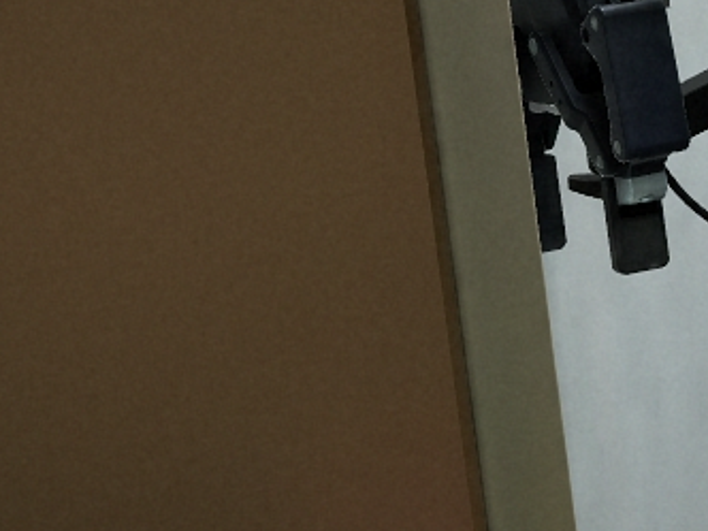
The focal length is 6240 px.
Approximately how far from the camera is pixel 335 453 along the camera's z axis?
122.5 cm

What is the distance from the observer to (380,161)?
3.975ft

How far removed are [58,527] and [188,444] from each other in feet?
0.099

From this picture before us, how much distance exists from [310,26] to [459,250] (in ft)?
0.184

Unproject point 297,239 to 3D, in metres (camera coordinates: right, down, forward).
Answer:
(-0.011, -0.005, 1.211)

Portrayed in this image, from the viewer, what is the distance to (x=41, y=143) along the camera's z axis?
119.1cm

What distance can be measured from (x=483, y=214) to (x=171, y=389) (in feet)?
0.230

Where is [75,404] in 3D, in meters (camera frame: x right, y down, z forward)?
(-0.054, 0.027, 1.207)

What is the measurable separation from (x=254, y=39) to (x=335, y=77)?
0.73 inches

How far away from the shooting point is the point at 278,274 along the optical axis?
1.212 meters

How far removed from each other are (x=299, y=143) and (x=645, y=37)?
113.1 centimetres

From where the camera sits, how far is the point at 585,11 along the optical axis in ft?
7.719

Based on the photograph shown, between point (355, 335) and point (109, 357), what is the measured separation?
0.162 ft

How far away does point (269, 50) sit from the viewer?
1199 mm

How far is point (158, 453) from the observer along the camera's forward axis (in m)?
1.215

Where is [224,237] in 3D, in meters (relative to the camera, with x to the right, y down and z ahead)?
(-0.025, -0.005, 1.207)

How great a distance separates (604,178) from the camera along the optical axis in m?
2.355

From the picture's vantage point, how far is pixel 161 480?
3.990 ft
